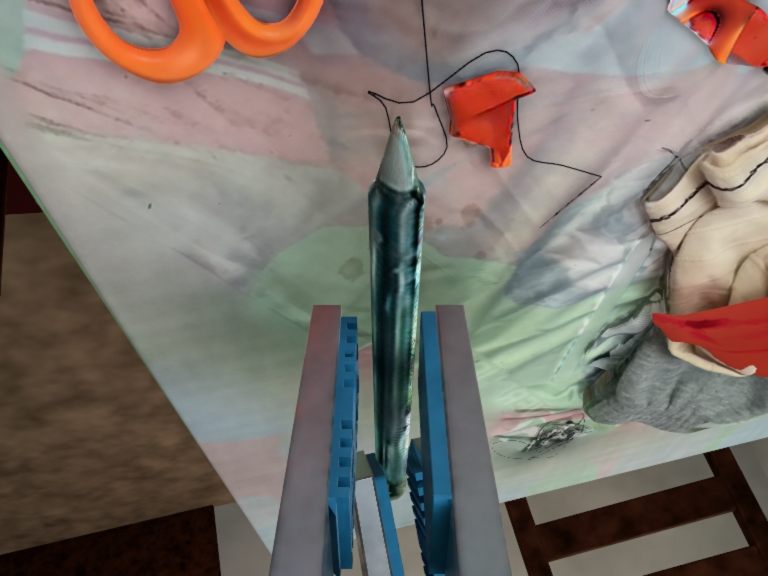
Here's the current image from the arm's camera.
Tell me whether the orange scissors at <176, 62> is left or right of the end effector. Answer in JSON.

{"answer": "left"}

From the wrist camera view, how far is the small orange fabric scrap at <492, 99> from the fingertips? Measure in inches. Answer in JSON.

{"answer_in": 4.8}

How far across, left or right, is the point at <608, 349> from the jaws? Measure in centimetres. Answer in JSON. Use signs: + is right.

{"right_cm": 13.3}

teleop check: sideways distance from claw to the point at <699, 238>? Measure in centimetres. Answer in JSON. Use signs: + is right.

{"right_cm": 14.4}

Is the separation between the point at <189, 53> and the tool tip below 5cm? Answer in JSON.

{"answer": false}

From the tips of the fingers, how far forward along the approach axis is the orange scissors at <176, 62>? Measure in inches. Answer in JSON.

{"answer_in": 3.3}

